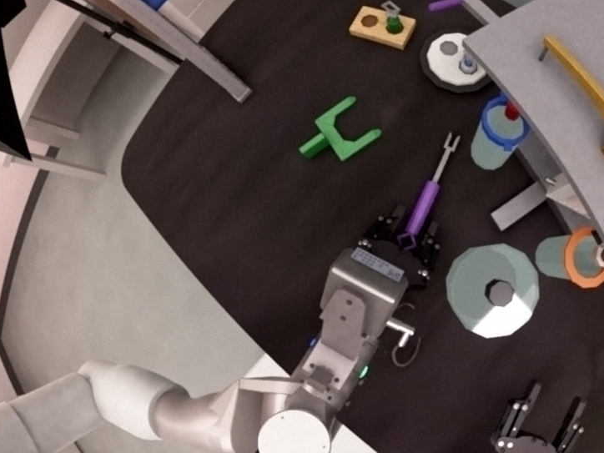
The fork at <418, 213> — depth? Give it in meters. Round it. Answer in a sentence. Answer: I'd estimate 0.38 meters.
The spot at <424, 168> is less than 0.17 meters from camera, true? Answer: No.
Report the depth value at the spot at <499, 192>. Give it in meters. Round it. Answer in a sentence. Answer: The depth is 0.36 meters.
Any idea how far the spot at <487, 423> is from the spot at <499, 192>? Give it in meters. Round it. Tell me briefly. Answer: Estimated: 0.30 meters.
